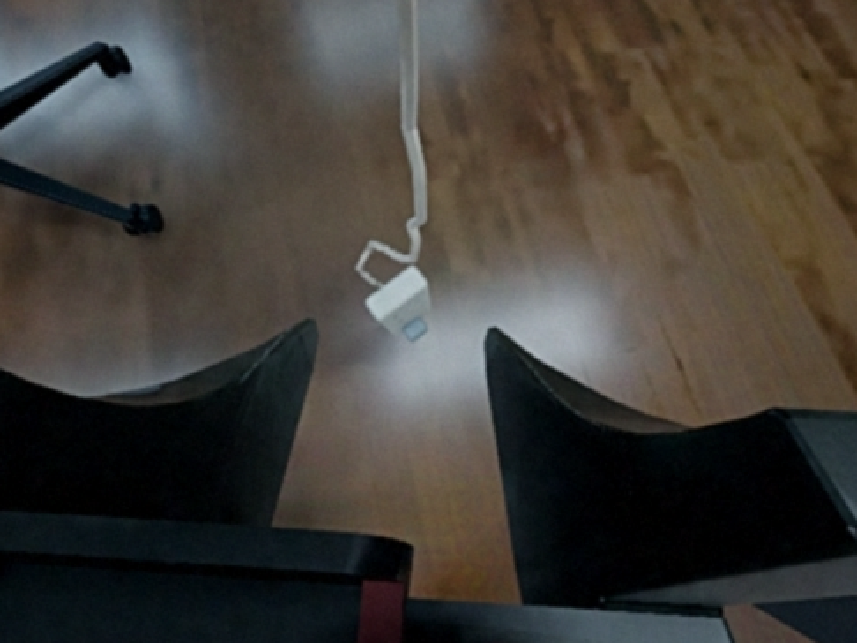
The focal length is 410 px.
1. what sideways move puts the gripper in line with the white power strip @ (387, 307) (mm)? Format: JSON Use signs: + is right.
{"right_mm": -27}
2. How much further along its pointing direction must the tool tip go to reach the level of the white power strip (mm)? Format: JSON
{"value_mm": 192}
